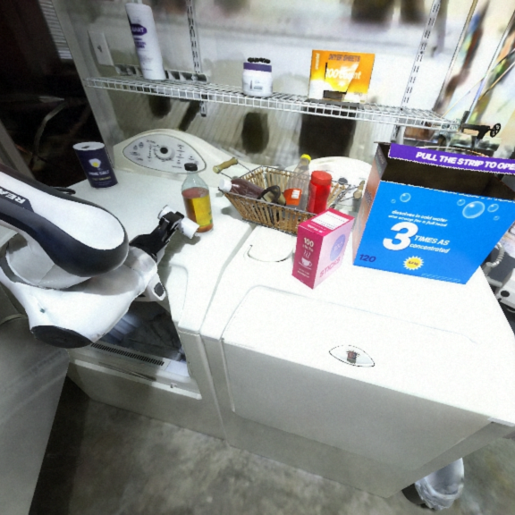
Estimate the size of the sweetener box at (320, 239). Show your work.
True size ≈ 19.4 cm
Opposite edges: (307, 286), (330, 207)
Size in the image = sqrt((330 - 307)^2 + (286 - 207)^2) = 82 px
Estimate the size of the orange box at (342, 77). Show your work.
True size ≈ 18.0 cm
Opposite edges: (310, 74), (370, 80)
Size in the image = sqrt((370 - 310)^2 + (80 - 74)^2) = 60 px
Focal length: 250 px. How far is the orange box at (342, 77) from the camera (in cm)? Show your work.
Depth = focal length * true size / size in the image = 250 * 18.0 / 60 = 75.0 cm
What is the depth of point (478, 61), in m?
0.876
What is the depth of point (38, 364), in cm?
67.8
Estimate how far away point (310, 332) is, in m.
0.538
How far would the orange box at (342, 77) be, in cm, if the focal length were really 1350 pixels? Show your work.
Depth = focal length * true size / size in the image = 1350 * 18.0 / 60 = 405.0 cm
